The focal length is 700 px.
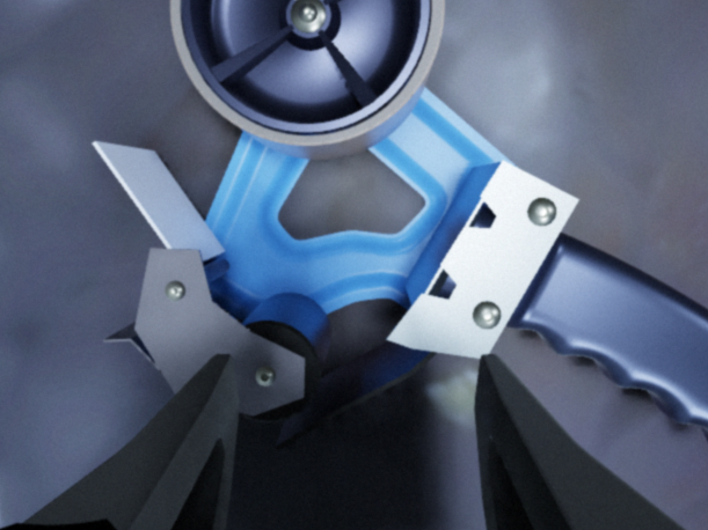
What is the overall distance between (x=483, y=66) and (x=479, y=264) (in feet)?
0.319

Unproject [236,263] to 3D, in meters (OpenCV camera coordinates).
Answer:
(-0.046, -0.001, 0.272)

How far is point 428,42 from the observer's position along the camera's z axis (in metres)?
0.213

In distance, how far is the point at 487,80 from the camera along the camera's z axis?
26.4cm

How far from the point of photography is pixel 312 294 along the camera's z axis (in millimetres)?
273

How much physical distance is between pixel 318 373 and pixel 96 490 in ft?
0.424

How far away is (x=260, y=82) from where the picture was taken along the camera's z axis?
226 millimetres

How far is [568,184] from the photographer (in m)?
0.267

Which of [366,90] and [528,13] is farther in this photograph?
[528,13]

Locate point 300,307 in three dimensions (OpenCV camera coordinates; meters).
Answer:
(-0.018, 0.015, 0.242)

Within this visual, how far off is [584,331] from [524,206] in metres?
0.050

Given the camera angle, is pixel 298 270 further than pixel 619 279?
Yes

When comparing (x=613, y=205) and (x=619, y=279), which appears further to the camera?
(x=613, y=205)

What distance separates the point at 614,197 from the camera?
0.268 meters

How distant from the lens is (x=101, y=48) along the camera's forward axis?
0.266 meters

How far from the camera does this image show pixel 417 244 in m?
0.270

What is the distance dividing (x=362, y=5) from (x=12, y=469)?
22.7 cm

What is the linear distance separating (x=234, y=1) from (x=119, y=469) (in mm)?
175

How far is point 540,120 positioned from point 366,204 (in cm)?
7.4

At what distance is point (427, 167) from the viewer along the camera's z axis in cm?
26.6

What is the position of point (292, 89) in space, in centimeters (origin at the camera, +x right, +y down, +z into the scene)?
(-2.0, -5.7, 22.6)
